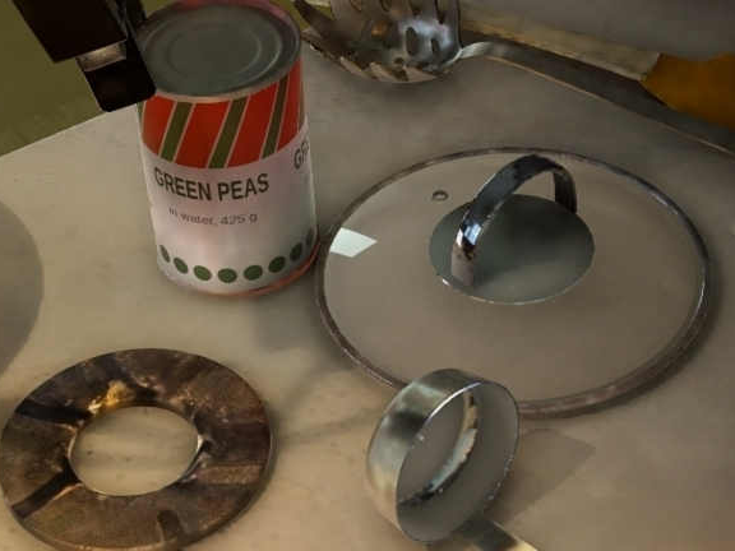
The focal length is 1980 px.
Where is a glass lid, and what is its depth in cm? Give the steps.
Location: (485, 292)
Edge pixels: (324, 239), (705, 316)
Size in the image = √((705 - 324)² + (316 - 239)²) = 389 px
Actual size ≈ 17.2 cm
Distance from the camera = focal length · actual size / size in the image = 1980 · 17.2 / 389 = 87.5 cm
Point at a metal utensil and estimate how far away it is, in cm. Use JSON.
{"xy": [439, 418], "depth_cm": 76.9}
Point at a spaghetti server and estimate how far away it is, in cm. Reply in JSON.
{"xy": [448, 33], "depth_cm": 98.1}
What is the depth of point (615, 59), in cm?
96.5
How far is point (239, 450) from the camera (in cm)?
80.1
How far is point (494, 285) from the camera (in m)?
0.84
